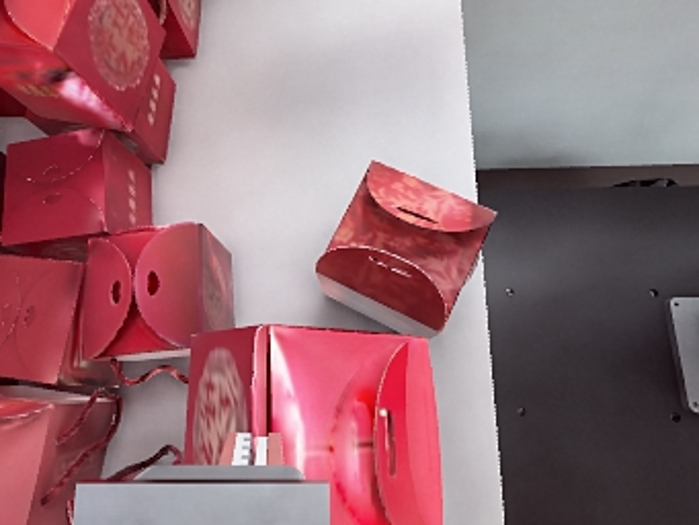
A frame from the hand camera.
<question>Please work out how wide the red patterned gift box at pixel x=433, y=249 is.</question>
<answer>92 mm</answer>
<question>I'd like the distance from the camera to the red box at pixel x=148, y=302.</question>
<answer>310 mm</answer>
